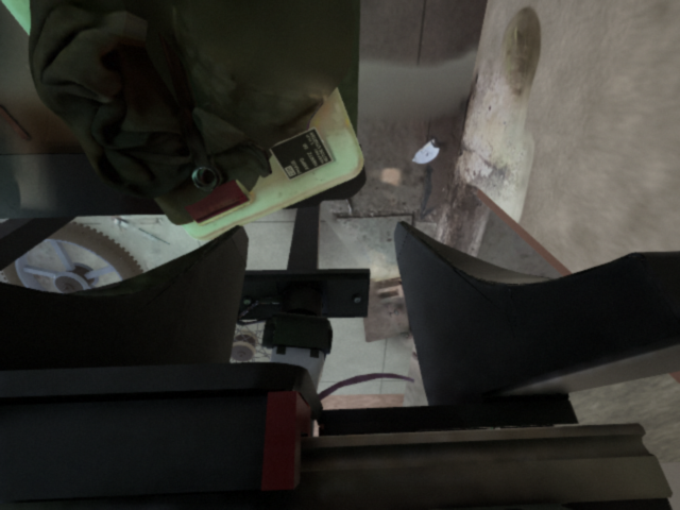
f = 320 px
Q1. In the actual world, pixel (x=538, y=337) is how far from the pale green box at (x=322, y=150)?
A1. about 289 millimetres

Q2. So how far away from us is pixel (x=474, y=339) in this picture?
A2. about 80 millimetres

Q3. Estimate the extra distance from the camera to pixel (x=322, y=98) compared with pixel (x=209, y=307).
A3. about 177 millimetres

Q4. Can you tell how far pixel (x=538, y=337) is from the camera?
A4. about 56 millimetres

Q5. Please compute the straight-line distance between pixel (x=209, y=307) and pixel (x=322, y=98).
A5. about 237 millimetres

